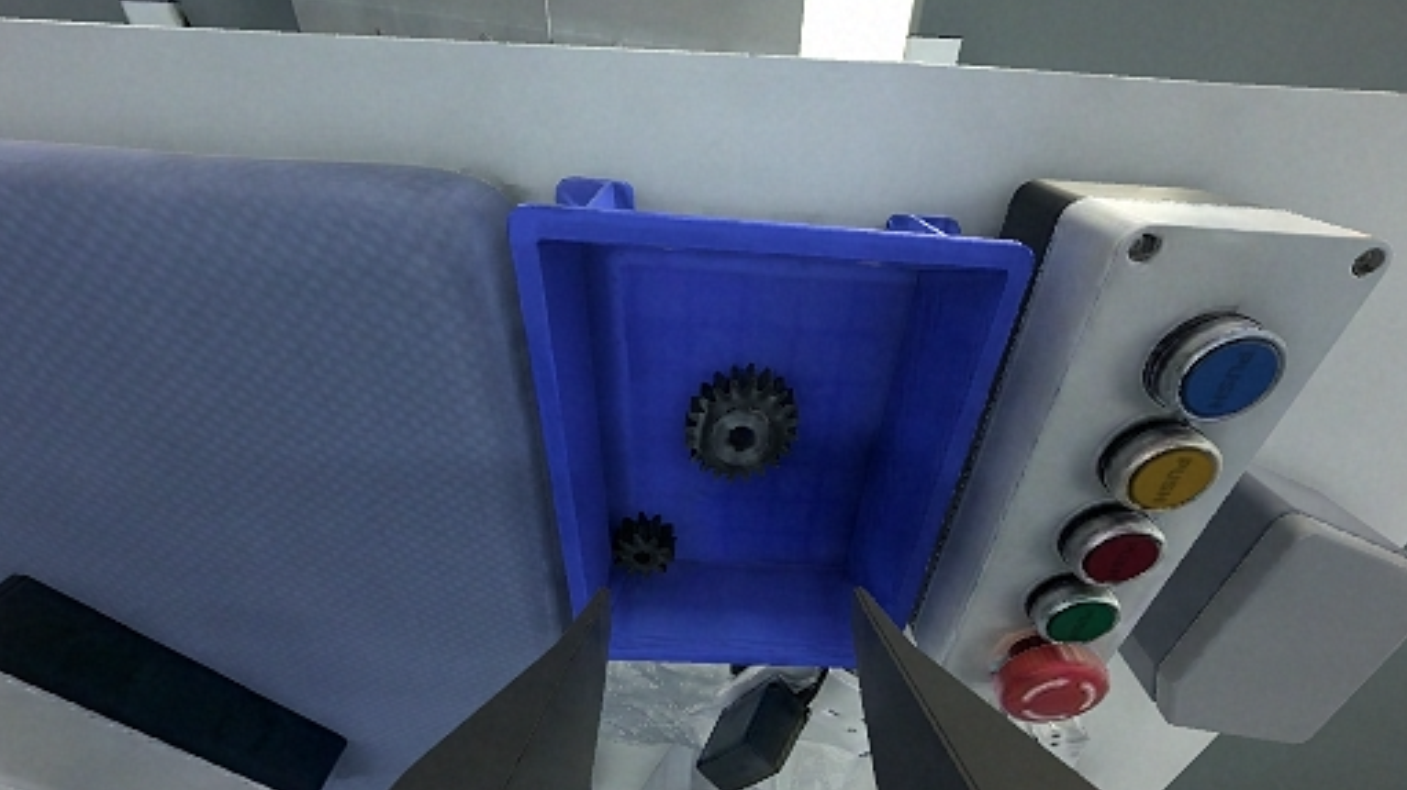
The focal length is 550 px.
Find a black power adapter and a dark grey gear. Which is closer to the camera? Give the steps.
Black power adapter: at (750, 750), depth ≈ 28.2 cm
Dark grey gear: at (717, 444), depth ≈ 23.2 cm
Depths: 23.2 < 28.2
Answer: dark grey gear
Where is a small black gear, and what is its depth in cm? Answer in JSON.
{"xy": [651, 554], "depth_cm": 26.7}
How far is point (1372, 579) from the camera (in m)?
0.217
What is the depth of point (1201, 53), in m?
0.757
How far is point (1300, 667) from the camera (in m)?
0.248
